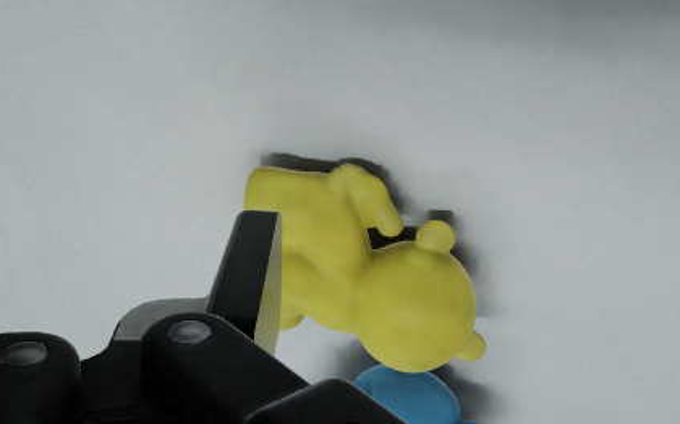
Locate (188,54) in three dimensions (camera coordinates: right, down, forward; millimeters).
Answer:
(-49, -51, 302)

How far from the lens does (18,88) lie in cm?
31.8

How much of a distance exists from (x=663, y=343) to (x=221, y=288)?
0.907 ft

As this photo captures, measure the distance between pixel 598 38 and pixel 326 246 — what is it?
0.358 ft

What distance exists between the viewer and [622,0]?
0.274 m

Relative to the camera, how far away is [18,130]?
0.330 meters

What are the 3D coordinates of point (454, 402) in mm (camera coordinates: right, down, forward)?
(44, 74, 369)

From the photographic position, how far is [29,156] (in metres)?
0.337

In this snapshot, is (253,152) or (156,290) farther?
(156,290)

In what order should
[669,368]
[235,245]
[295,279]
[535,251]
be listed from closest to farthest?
[235,245]
[295,279]
[535,251]
[669,368]

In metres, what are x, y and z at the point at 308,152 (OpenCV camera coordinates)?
(-0.011, -0.020, 0.323)

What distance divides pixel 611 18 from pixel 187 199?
16.0 centimetres

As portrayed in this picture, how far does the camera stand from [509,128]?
307 millimetres

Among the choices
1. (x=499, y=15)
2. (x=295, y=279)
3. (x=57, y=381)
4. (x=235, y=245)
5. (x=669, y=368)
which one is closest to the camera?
(x=57, y=381)

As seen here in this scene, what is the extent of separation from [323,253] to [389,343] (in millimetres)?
39

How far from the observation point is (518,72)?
29.3 centimetres

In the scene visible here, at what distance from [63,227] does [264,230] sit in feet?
0.761

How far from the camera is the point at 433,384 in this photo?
1.201 ft

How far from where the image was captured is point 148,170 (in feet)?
1.100

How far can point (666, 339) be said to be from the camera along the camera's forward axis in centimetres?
36.1

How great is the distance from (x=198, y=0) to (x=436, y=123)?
0.086m

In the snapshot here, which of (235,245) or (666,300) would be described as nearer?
(235,245)

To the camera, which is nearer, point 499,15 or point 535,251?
point 499,15
